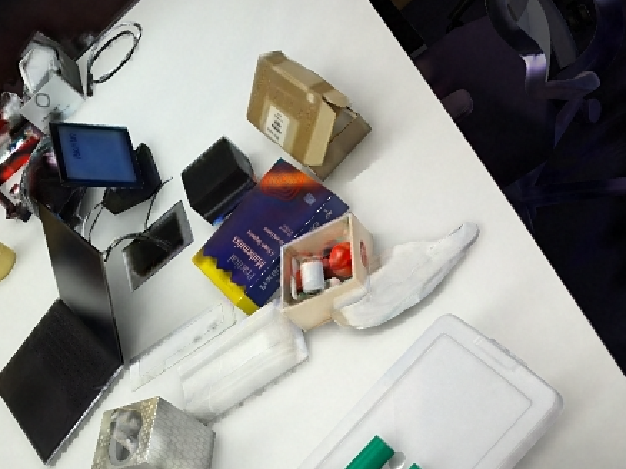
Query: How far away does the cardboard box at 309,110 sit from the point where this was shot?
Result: 1.52 m.
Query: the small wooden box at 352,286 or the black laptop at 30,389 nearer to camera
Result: The small wooden box.
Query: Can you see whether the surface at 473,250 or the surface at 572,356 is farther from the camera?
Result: The surface at 473,250.
